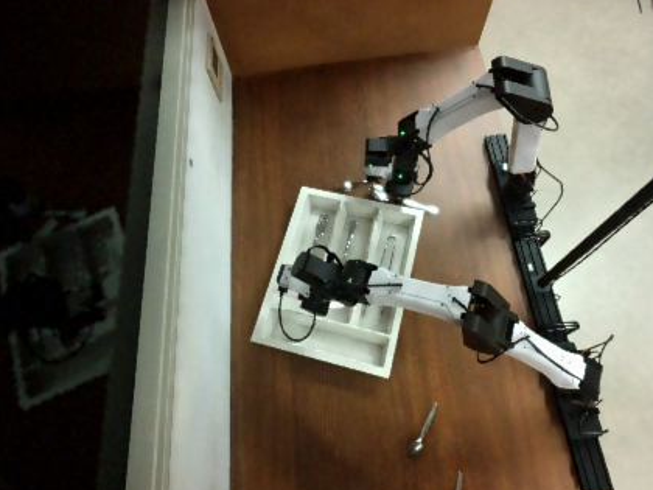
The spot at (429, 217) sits 123cm from the camera.
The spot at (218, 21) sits 129cm from the camera.
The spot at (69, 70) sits 61cm from the camera.
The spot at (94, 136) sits 66cm from the camera.
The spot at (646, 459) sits 162cm from the camera.
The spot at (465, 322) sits 75cm from the camera.
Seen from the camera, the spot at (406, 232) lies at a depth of 122cm.
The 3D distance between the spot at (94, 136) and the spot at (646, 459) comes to 197cm.
